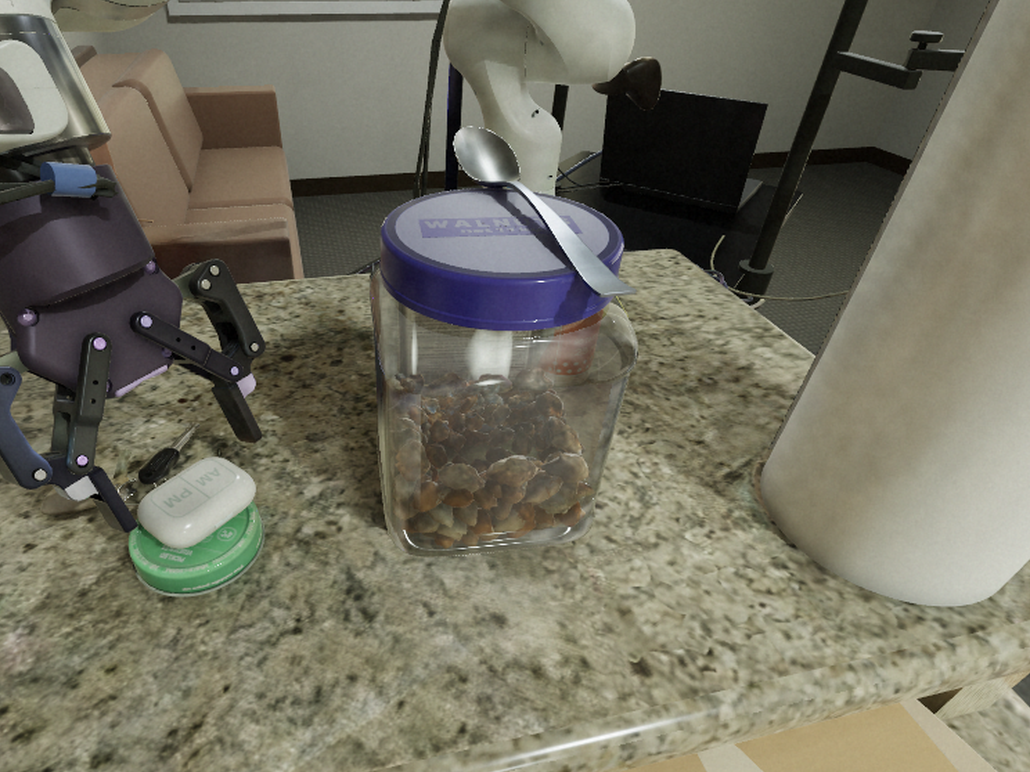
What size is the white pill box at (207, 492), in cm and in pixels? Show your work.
Actual span ≈ 5.8 cm
Endpoints: (151, 533), (241, 469)
Span in pixels = √((241 - 151)² + (533 - 469)²) = 110 px
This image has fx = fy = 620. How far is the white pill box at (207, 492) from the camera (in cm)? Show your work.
Distance from the camera = focal length × actual span / span in pixels = 620 × 5.8 / 110 = 32.7 cm
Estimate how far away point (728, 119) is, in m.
1.297
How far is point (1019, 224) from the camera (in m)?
0.234
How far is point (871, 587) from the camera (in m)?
0.337
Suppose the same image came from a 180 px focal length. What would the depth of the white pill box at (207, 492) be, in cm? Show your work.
Distance from the camera = focal length × actual span / span in pixels = 180 × 5.8 / 110 = 9.5 cm
